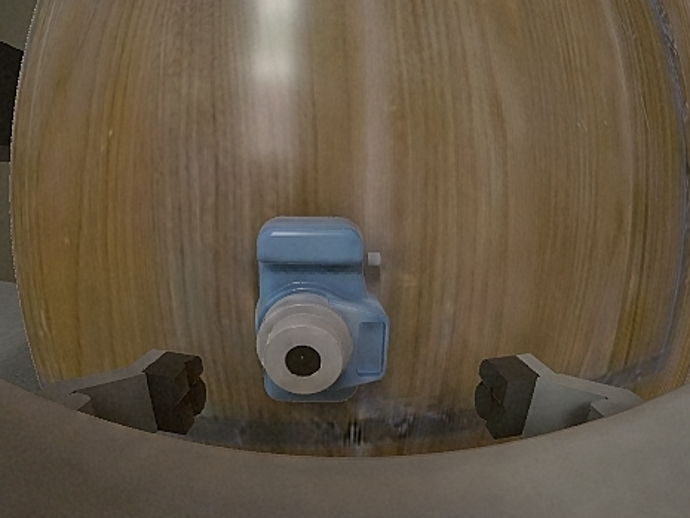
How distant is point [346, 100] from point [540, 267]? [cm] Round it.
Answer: ~13 cm
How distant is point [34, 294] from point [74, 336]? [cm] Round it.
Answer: ~4 cm
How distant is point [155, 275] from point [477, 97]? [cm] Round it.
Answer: ~18 cm
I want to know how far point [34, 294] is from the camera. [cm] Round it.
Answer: ~15 cm
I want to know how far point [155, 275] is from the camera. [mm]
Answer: ~152 mm
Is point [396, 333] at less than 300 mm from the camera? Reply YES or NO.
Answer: YES
